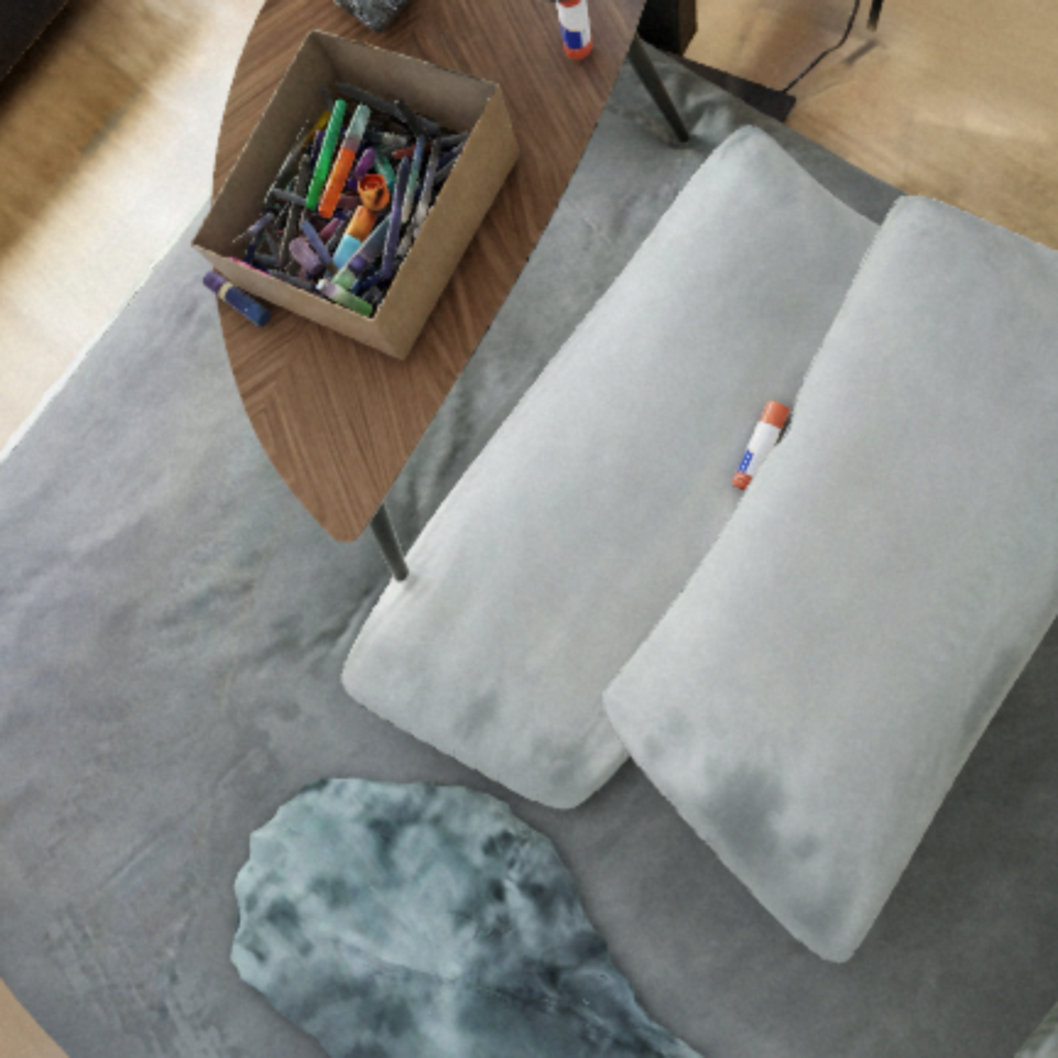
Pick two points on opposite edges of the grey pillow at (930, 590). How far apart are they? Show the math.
True size ≈ 32.7 cm
Edges: (751, 479), (1031, 653)
Size in pixels = √((1031 - 751)² + (653 - 479)²) = 330 px
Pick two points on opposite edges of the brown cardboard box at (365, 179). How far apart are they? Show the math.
True size ≈ 25.4 cm
Edges: (293, 310), (430, 63)
Size in pixels = √((430 - 293)² + (310 - 63)²) = 282 px
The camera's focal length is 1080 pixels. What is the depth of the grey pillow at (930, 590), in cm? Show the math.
Distance from the camera = focal length · true size / size in pixels = 1080 · 32.7 / 330 = 107.0 cm
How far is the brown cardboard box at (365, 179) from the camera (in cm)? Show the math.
Distance from the camera = focal length · true size / size in pixels = 1080 · 25.4 / 282 = 97.3 cm
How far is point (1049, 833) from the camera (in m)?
1.26
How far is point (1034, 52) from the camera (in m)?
1.90
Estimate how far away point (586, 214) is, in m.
1.53
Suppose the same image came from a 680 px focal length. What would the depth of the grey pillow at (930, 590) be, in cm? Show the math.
Distance from the camera = focal length · true size / size in pixels = 680 · 32.7 / 330 = 67.4 cm
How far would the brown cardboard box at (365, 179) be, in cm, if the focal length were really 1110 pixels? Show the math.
Distance from the camera = focal length · true size / size in pixels = 1110 · 25.4 / 282 = 100.0 cm
